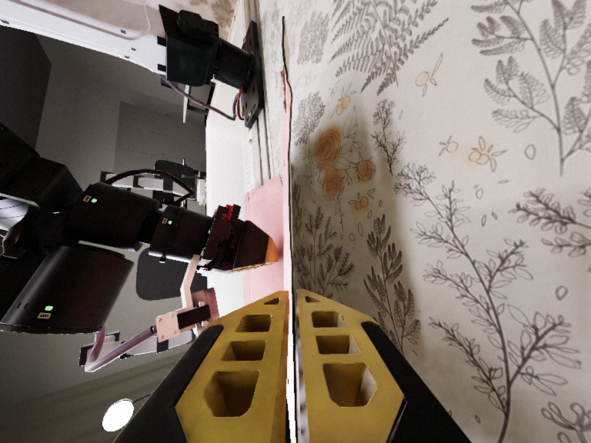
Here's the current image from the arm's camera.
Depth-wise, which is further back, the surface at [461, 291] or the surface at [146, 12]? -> The surface at [146, 12].
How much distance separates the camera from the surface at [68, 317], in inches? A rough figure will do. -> 5 inches.
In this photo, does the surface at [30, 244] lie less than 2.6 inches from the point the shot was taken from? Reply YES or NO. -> NO.
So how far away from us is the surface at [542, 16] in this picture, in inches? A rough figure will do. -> 3 inches.
